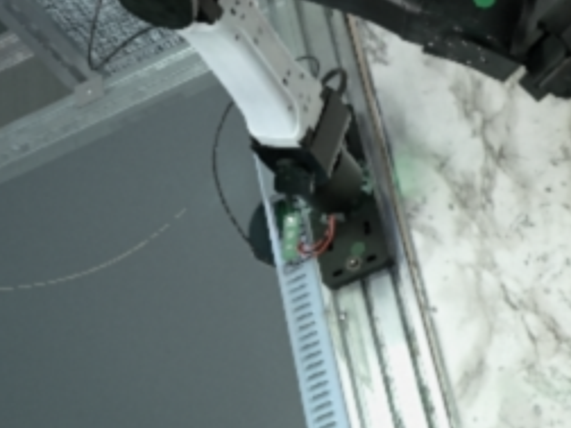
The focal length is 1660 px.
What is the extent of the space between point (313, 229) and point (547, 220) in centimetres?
23.3

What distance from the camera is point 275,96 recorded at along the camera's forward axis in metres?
1.417

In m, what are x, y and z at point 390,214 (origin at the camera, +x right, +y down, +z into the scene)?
(0.100, 0.000, 1.581)

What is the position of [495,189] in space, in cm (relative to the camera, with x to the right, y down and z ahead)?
(19.5, -2.3, 153.9)

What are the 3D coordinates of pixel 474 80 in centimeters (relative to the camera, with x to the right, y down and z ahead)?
(18.5, -13.1, 161.6)

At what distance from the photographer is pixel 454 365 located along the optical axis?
146.3 cm

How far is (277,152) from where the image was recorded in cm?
148.5

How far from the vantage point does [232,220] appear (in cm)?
164.4

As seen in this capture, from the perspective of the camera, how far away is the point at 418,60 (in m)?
1.664

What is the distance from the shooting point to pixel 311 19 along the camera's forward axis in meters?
1.761

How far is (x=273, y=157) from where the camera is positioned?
1.497 meters

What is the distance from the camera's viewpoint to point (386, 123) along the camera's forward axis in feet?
5.382

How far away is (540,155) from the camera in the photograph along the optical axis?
1.534 meters
